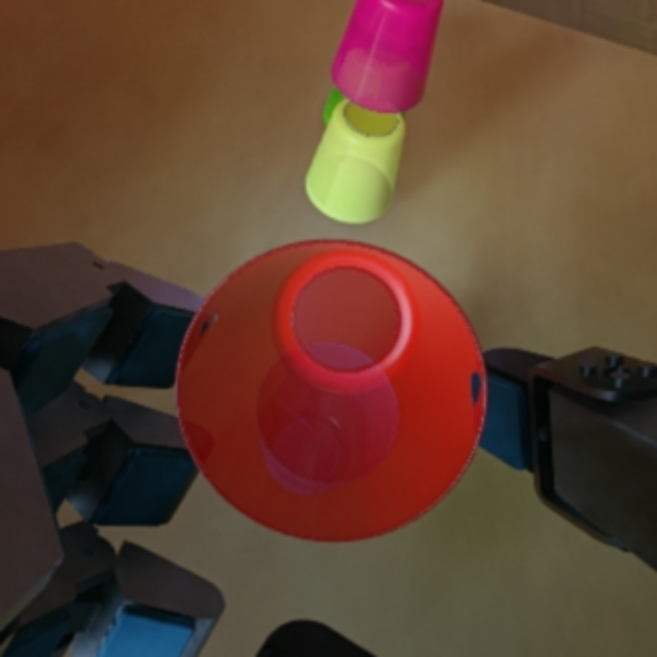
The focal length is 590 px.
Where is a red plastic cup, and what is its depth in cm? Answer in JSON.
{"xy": [361, 375], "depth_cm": 23.0}
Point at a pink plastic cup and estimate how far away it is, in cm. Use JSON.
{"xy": [381, 41], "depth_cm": 40.7}
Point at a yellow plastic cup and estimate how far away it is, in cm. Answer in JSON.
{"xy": [355, 190], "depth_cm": 46.5}
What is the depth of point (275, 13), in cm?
63.1
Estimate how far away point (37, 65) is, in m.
0.520
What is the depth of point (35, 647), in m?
0.122
